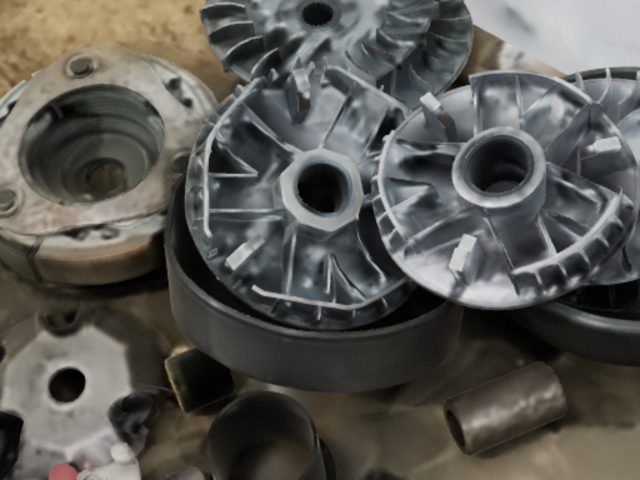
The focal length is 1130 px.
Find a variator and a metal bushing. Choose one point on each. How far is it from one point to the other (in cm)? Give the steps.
Variator: pixel (578, 220), depth ~ 45.2 cm
Metal bushing: pixel (493, 403), depth ~ 44.9 cm
Offset in the image plane ~ 8.0 cm
Depth offset = 45.2 - 44.9 = 0.3 cm
Straight-line distance = sqrt(offset in the image plane**2 + depth offset**2) = sqrt(8.0**2 + 0.3**2) = 8.0 cm
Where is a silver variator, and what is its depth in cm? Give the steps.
Location: (230, 186)
Edge pixels: (296, 70), (303, 328)
Size in the image = sqrt((303 - 296)**2 + (328 - 70)**2) = 258 px
Physical size ~ 11.0 cm
Distance = focal length * physical size / size in the image = 1130 * 11.0 / 258 = 48.2 cm
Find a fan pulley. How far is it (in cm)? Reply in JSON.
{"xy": [374, 24], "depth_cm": 57.2}
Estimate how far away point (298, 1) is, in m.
0.59
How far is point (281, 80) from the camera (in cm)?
51.3
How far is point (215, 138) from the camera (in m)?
0.49
